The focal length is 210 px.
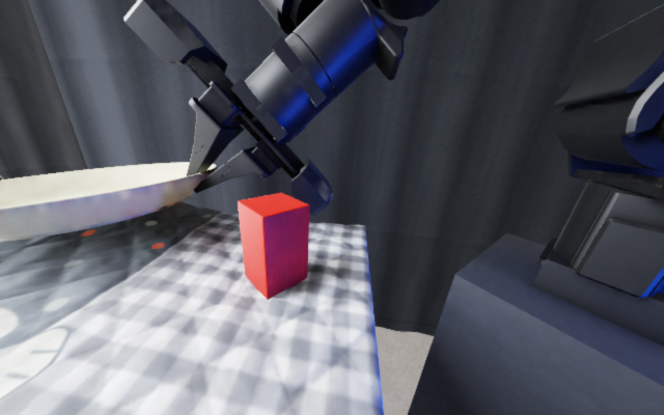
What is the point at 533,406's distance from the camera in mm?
141

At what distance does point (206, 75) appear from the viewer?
16.6 centimetres

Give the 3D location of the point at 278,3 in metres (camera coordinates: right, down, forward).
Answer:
(-0.041, -0.155, 0.158)

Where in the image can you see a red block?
(271,231)

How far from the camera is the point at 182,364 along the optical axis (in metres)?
0.092

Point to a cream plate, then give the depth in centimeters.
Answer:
(80, 205), 12.4 centimeters

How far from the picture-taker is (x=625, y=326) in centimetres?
12.8

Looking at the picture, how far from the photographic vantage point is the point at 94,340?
0.100 meters

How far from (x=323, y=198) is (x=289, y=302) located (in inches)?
3.52

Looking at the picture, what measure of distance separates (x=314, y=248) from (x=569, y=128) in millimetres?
210

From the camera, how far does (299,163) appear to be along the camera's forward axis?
0.197 meters

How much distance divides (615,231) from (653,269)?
23 mm

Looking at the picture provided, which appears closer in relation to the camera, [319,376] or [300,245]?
[319,376]

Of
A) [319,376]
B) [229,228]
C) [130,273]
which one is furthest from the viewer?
[229,228]

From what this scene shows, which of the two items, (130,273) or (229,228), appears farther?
(229,228)

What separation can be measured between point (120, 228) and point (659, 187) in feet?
1.251

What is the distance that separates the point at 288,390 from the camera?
85 mm

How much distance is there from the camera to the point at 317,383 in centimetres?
8.8

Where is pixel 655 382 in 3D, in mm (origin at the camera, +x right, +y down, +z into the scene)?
(156, 85, 100)
